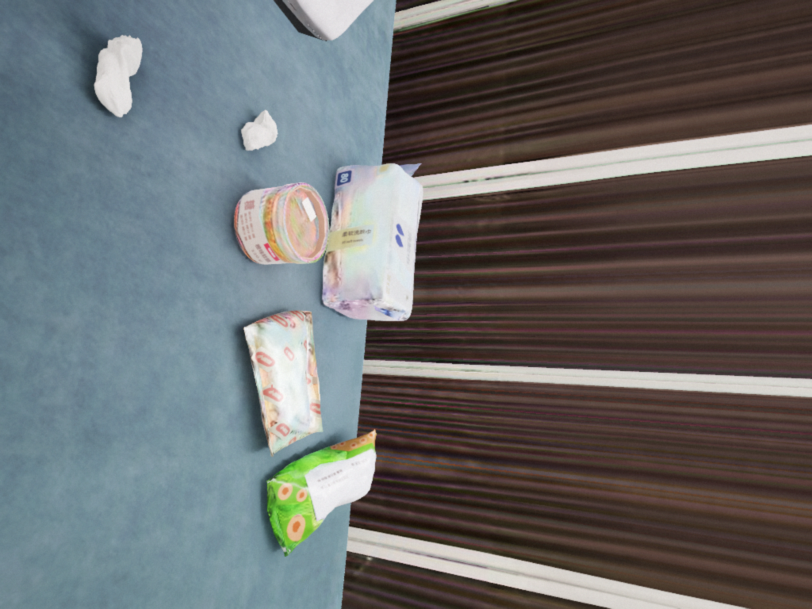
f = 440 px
- how long the packet near 289,370 in real life
(1) 0.15m
(2) 0.31m
(3) 0.65m
- 1
- what depth is the round container near 266,248 at
(1) 0.21m
(2) 0.09m
(3) 0.99m
(4) 0.45m
- 4
- real length of the bag near 289,492?
(1) 0.09m
(2) 0.17m
(3) 0.04m
(4) 0.02m
- 2
